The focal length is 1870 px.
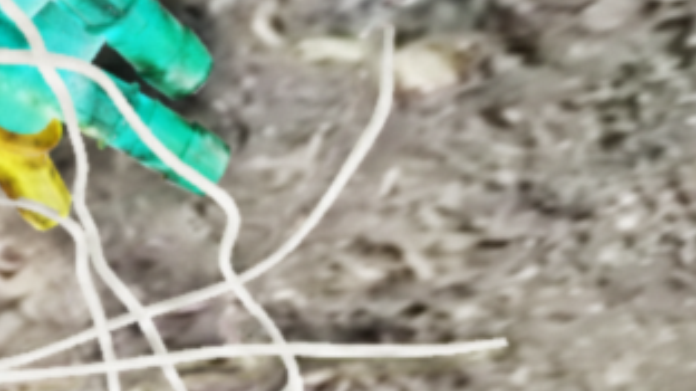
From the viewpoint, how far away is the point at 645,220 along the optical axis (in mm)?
446

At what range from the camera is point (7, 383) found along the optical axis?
501 mm

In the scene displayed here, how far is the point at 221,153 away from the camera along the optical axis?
0.444 metres

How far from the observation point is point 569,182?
44.6 cm

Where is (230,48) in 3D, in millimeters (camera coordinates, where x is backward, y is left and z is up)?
(-445, 28, 35)

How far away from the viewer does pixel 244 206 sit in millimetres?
471

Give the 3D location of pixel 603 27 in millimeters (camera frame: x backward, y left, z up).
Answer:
(-424, -58, 38)

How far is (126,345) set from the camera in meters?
0.494

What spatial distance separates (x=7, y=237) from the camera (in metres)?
0.477

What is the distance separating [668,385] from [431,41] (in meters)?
0.108

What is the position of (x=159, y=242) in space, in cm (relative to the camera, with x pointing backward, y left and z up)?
(-47.6, 4.8, -1.2)

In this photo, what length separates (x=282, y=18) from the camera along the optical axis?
0.444m

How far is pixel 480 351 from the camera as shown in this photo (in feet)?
1.582
